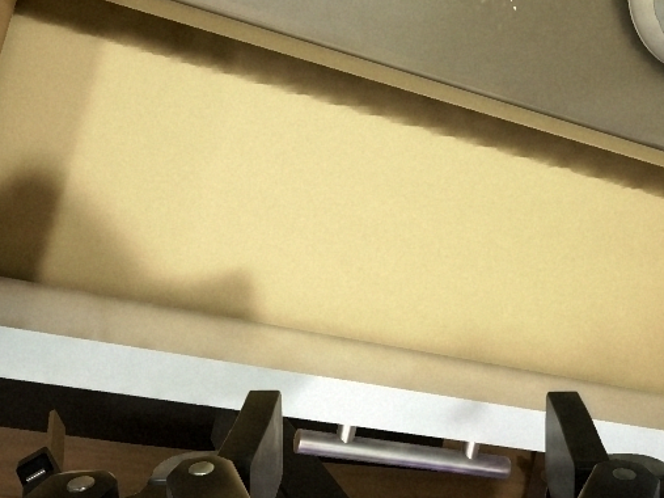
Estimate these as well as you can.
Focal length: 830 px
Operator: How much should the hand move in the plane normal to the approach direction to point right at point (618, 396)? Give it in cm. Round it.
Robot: The gripper should go 13 cm to the right and 12 cm down.
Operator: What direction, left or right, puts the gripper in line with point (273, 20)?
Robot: Left.
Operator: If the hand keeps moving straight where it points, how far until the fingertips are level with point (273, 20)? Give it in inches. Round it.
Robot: About 5 in along the axis.
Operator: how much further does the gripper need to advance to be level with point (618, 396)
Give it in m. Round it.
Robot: 0.31 m from the fingertips.
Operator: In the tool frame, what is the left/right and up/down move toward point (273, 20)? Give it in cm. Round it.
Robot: The sideways and vertical offset from the gripper's axis to point (273, 20) is 5 cm to the left and 10 cm up.
